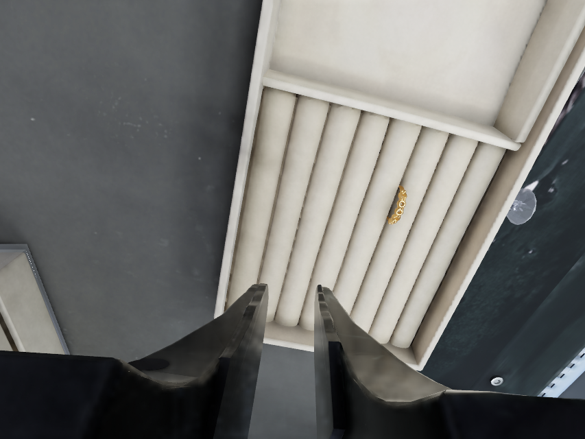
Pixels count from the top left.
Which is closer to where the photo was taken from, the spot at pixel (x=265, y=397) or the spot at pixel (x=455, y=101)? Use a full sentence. Between the spot at pixel (x=455, y=101) and the spot at pixel (x=265, y=397), the nearer to the camera turns out to be the spot at pixel (x=455, y=101).
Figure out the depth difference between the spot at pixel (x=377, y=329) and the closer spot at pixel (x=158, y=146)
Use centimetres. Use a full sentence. Measured from the camera, the spot at pixel (x=377, y=329) sits behind the spot at pixel (x=158, y=146) by 3.3 cm.
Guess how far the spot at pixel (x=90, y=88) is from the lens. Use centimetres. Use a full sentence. The camera sees the spot at pixel (x=90, y=88) at a depth of 18.8 cm.
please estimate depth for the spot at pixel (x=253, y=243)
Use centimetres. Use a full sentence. Measured from the camera, the spot at pixel (x=253, y=243) is 20.9 cm away.
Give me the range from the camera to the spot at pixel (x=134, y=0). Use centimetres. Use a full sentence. The spot at pixel (x=134, y=0) appears at a camera distance of 17.0 cm.
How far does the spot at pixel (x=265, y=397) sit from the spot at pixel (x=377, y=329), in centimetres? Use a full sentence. The actual distance between the spot at pixel (x=377, y=329) and the spot at pixel (x=265, y=397) is close to 11.6 cm.
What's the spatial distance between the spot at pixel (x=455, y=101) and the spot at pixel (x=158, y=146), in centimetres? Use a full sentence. As the crow flies, the spot at pixel (x=455, y=101) to the spot at pixel (x=158, y=146) is 15.6 cm.
